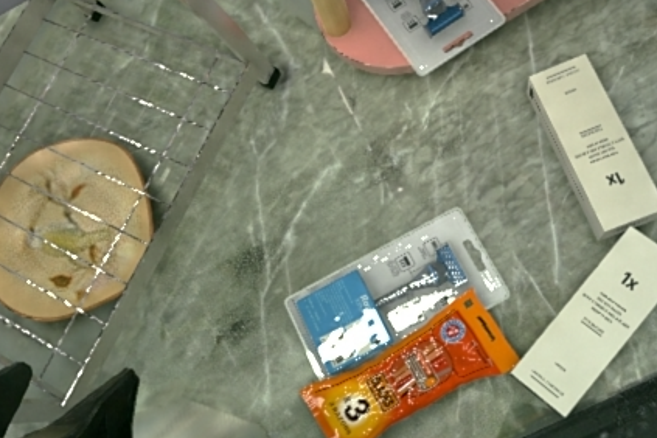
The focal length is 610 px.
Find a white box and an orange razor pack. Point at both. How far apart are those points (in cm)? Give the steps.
White box: pixel (625, 300), depth: about 51.5 cm
Orange razor pack: pixel (370, 390), depth: about 54.7 cm
Gap across the image: about 22.9 cm
Depth gap = 54.7 - 51.5 = 3.2 cm
Straight-line distance = sqrt(gap across the image^2 + depth gap^2) = sqrt(22.9^2 + 3.2^2) = 23.1 cm
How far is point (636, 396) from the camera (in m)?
0.53
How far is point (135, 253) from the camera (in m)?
0.64
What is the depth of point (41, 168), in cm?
68.8
